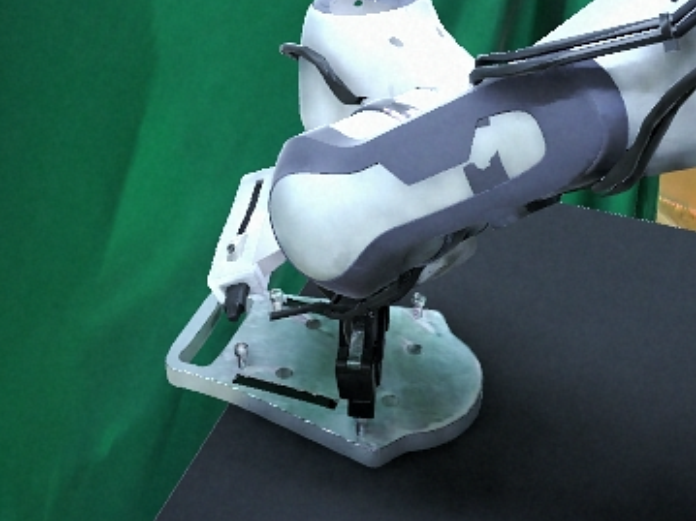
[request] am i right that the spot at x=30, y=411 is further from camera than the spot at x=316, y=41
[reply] yes
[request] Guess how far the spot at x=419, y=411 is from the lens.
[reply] 95.8cm
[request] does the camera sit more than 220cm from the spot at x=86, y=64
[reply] no
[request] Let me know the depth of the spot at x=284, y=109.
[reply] 108.0cm
